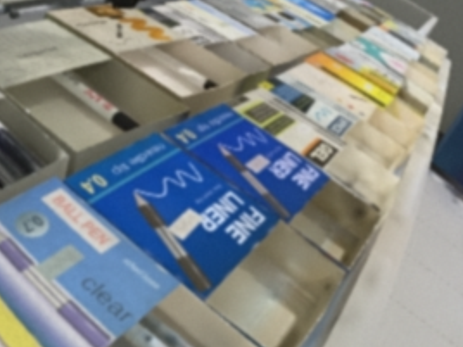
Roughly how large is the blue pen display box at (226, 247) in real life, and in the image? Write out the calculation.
Physical size ≈ 14.8 cm
Edges: (112, 154), (317, 322)
Size in pixels = √((317 - 112)² + (322 - 154)²) = 265 px
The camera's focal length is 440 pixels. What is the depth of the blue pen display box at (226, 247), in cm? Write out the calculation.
Depth = focal length × physical size / size in pixels = 440 × 14.8 / 265 = 24.6 cm
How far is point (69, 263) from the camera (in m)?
0.18
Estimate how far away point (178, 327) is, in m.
0.20
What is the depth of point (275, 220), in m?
0.24
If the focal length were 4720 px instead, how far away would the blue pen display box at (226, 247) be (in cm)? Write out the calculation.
Depth = focal length × physical size / size in pixels = 4720 × 14.8 / 265 = 263.6 cm
